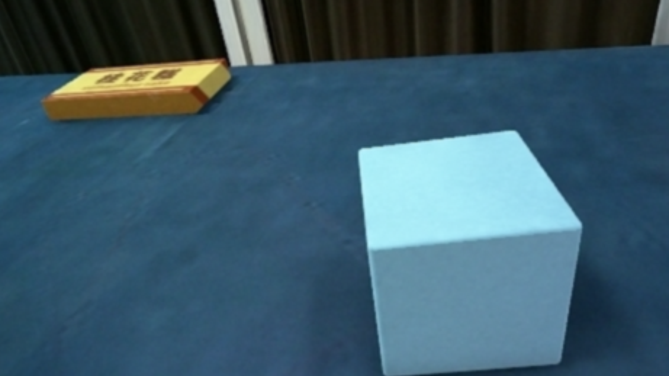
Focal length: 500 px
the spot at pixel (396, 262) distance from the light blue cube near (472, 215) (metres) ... 0.02
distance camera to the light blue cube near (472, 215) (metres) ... 0.12
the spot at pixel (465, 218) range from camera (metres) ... 0.12
